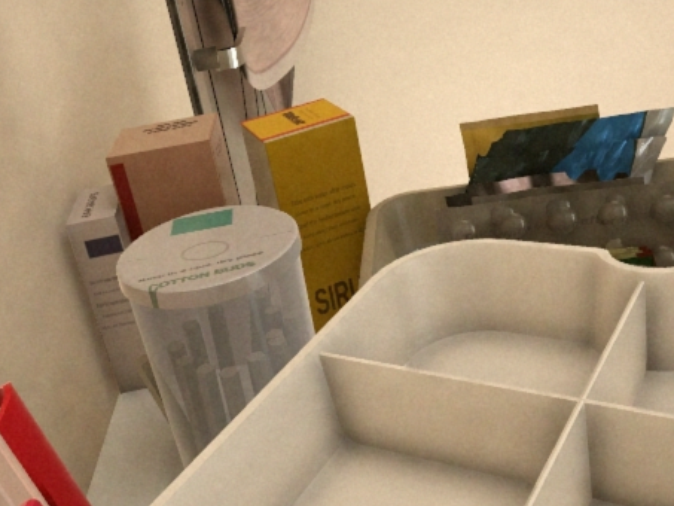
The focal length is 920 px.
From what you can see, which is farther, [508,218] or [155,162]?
[155,162]

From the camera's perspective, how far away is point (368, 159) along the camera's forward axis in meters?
1.95

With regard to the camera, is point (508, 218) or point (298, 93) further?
point (298, 93)

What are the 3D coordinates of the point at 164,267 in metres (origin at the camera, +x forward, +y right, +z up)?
(0.385, -0.072, -0.006)

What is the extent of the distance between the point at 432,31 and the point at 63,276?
1473 mm

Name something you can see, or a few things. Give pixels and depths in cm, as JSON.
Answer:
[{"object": "mustard-yellow sachet", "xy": [482, 130], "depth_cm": 49.2}, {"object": "blue foil wrapper", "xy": [640, 161], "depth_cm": 48.4}]

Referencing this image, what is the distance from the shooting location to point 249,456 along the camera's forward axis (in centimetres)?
25.8

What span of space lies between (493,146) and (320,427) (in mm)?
251

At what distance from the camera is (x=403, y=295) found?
326mm

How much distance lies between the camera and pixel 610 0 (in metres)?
1.82

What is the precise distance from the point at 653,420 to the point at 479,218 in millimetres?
189

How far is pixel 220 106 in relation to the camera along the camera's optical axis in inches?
45.83

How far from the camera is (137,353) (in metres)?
0.51

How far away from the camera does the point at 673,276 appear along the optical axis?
286 mm

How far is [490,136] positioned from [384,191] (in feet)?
4.91

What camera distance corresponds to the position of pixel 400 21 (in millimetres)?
1823

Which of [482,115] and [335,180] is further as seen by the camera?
[482,115]

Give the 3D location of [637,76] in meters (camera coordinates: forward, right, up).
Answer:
(1.889, 0.627, 0.368)
